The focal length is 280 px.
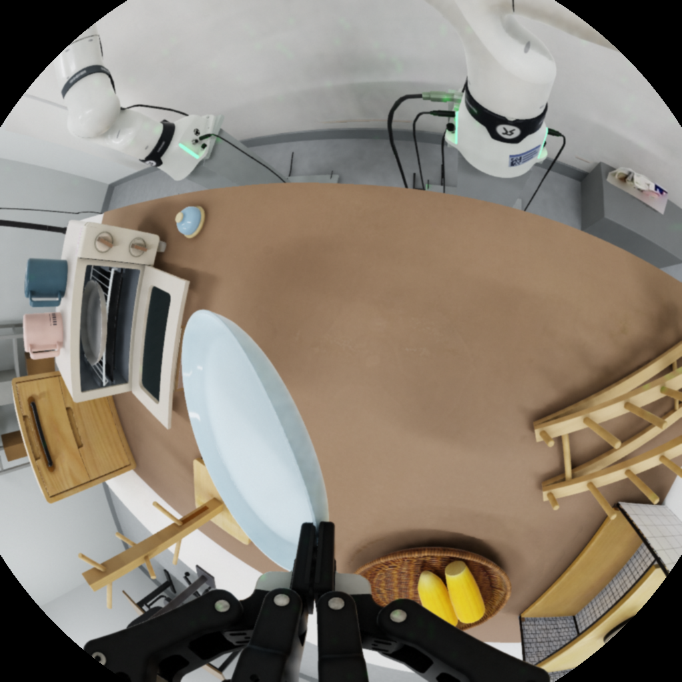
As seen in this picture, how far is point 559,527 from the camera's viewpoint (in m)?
0.259

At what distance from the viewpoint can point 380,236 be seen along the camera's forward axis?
334mm

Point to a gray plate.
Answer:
(96, 324)

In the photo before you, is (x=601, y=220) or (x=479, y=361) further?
(x=601, y=220)

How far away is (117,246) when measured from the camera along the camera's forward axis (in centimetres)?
37.7

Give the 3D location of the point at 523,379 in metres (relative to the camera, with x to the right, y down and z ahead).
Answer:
(0.219, 0.046, 0.282)

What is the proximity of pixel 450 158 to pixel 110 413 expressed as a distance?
156.2cm

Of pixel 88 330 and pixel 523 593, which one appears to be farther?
pixel 88 330

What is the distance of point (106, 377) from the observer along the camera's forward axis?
1.546 feet

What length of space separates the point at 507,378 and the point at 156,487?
0.873m

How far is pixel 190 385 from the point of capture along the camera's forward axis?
8.62 inches

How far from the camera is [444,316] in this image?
0.312 meters

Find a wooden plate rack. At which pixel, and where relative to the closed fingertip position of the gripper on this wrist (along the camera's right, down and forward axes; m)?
(557, 487), offset (0.288, 0.102, 0.140)

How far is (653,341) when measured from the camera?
8.04 inches

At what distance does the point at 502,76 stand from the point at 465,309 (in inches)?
11.12

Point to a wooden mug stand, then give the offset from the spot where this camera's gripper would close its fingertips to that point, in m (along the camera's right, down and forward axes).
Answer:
(220,511), offset (-0.239, 0.266, 0.356)

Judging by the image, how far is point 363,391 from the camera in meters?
0.355

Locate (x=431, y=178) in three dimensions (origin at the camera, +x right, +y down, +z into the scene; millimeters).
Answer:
(379, -675, 976)

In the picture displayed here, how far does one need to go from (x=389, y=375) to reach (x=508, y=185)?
0.455m

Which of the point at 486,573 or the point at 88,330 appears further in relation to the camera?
the point at 88,330

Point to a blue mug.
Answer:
(37, 274)

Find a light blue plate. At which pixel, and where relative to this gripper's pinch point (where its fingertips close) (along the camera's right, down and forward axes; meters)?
[226, 395], offset (-0.071, -0.048, 0.078)

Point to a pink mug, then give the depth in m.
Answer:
(40, 330), 0.316 m
